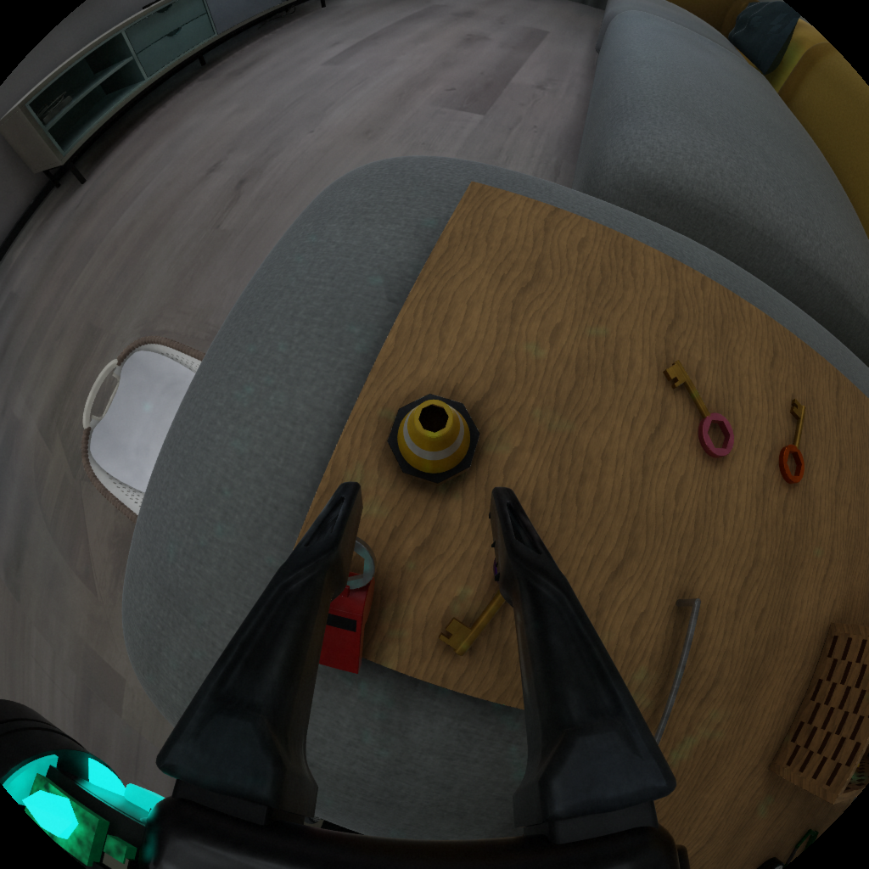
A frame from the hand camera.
Input: Let's figure out how wide the yellow cone at [425, 462] is. Answer in a sentence.
Output: It's about 0.033 m across.
Input: Tell me the distance between the camera and the pink-headed key at [714, 417]. Tell me briefly.
Output: Maybe 0.153 m.
